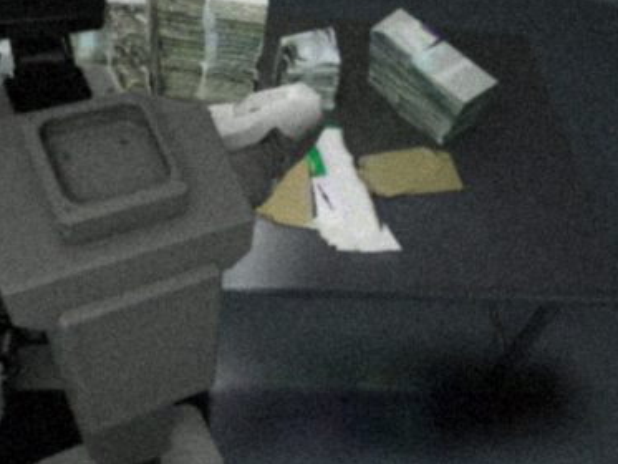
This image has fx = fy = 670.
### Tell me the distance from the camera to the spot at column 98, row 83. Give it in m. Roughly is fine. Number only.
0.9

### how far away is the tan cardboard sheet @ column 403, row 178 from the long white sheet @ column 368, row 236
Give it in m. Roughly is fine. Number only.
0.3

### The long white sheet @ column 368, row 236 — depth? Give it in m. Roughly is fine. Number only.
1.8

### the tan cardboard sheet @ column 403, row 178 further than 4 m from cam
(yes/no)
No.

### depth of the spot at column 25, row 17
Give it in m. Roughly is fine. Number only.
0.8

### distance camera the spot at column 446, row 164
Give it in m. Roughly is fine. Number only.
2.1

### From the spot at column 446, row 164, how far is the spot at column 176, row 448? Give it in m. Roughly is fine. Number only.
1.2

